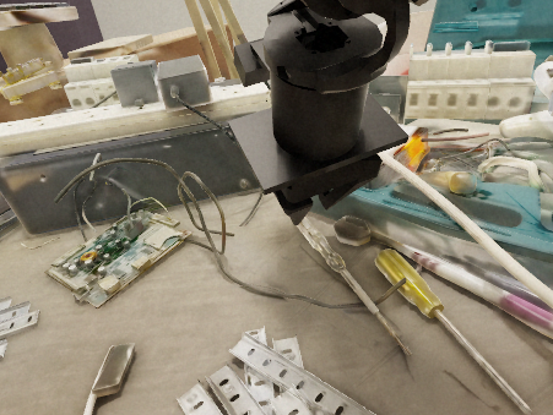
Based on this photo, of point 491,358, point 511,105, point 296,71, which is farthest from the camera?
point 511,105

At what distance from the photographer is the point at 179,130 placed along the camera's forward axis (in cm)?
40.9

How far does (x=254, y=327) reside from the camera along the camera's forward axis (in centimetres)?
26.8

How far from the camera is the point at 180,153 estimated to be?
403 mm

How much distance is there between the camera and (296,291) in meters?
0.29

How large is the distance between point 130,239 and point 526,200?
0.35 meters

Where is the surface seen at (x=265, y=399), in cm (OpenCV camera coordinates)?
(-0.7, 11.3, 22.0)

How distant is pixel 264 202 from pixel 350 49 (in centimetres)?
24.9

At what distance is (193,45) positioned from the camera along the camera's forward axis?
0.94 meters

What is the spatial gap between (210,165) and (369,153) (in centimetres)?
22.5

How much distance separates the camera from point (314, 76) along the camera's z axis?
177mm

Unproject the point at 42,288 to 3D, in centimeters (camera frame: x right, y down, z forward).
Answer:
(-21.1, 7.3, 33.3)

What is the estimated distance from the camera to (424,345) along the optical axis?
0.24m

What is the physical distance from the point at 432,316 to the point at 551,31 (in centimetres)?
44.1

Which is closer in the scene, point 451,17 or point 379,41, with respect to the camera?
point 379,41

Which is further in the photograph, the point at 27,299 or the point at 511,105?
the point at 511,105

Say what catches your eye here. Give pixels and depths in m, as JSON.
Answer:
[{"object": "white breaker block", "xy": [504, 89], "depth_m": 0.356}, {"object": "yellow screwdriver", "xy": [386, 267], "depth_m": 0.284}, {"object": "green circuit board", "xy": [107, 268], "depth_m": 0.340}, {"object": "white cable", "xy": [530, 283], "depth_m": 0.218}, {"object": "long perforated strip", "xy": [227, 392], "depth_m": 0.222}]

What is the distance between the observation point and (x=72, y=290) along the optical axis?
0.32 metres
